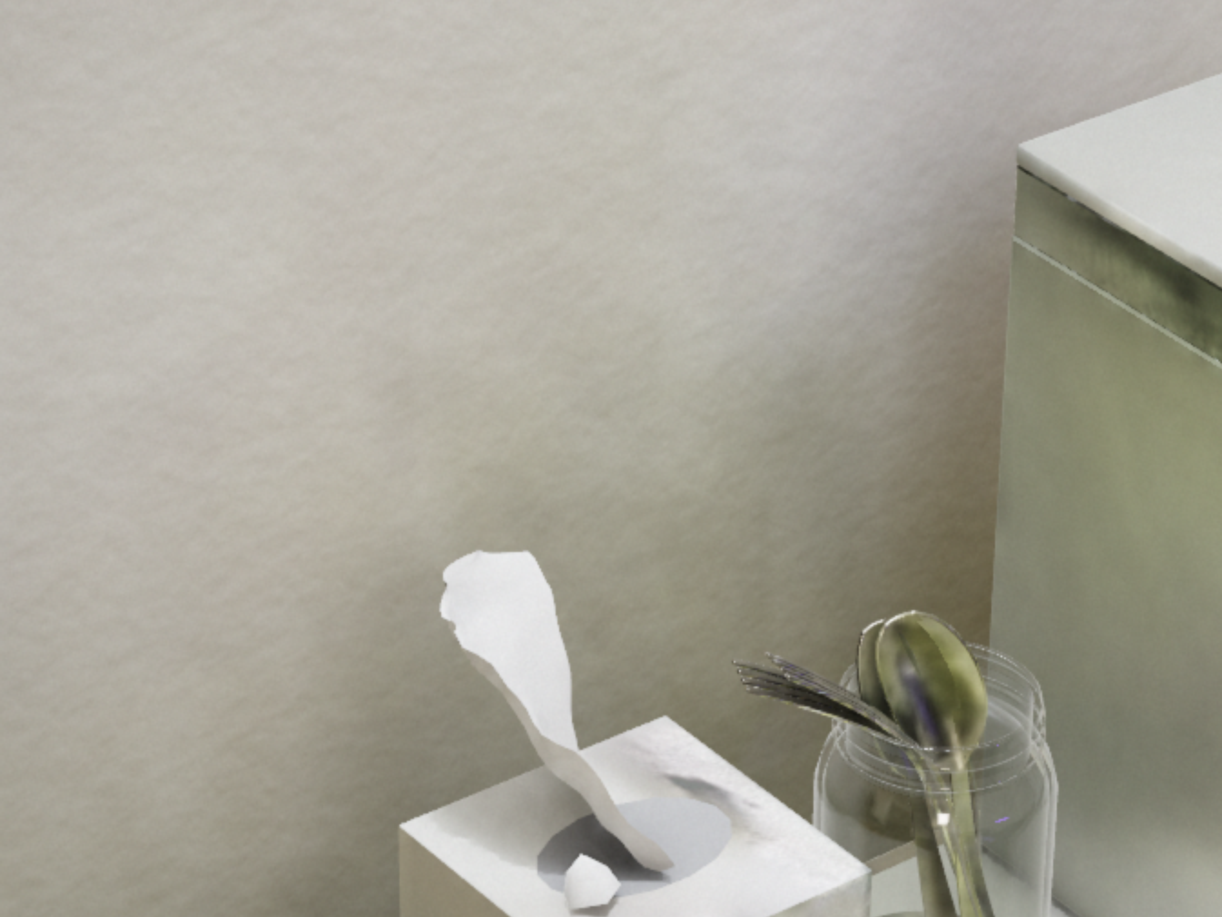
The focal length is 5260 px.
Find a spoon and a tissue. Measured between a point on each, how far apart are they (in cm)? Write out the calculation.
Spoon: at (941, 661), depth ≈ 177.8 cm
Tissue: at (485, 609), depth ≈ 173.5 cm
Difference across the image ≈ 15.1 cm
Depth difference = 177.8 - 173.5 = 4.3 cm
Total distance = √(difference across the image² + depth difference²) = √(15.1² + 4.3²) = 15.7 cm
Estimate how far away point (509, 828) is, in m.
1.72
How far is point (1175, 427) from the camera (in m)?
1.77
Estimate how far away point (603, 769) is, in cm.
175.5
